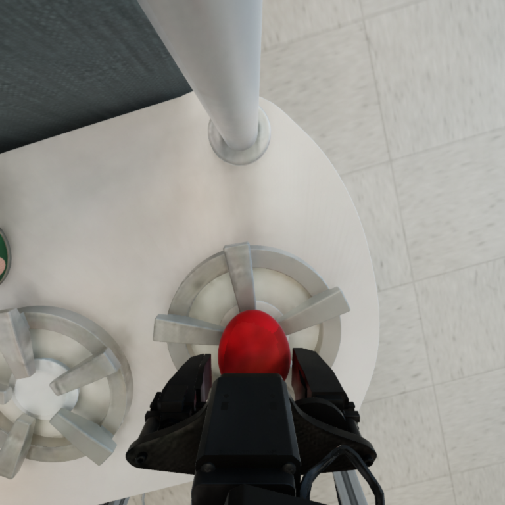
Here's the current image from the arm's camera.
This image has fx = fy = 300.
how far to the point at (x=227, y=310) from gripper tips in each direction
Move 18 millimeters left, 22 millimeters up and 45 millimeters forward.
Is the point at (x=142, y=75) sitting left or right of the fingertips?
That's left.
State whether the point at (x=69, y=104) appears left or right of the gripper.
Left.
In the camera on the hand, the point at (x=142, y=75) is how much up or down from the gripper center line?
About 177 millimeters up.
Determine the vertical component, in the gripper camera image, of the point at (x=69, y=104)'s offset from the gripper's pointing line.
Approximately 165 millimeters up.
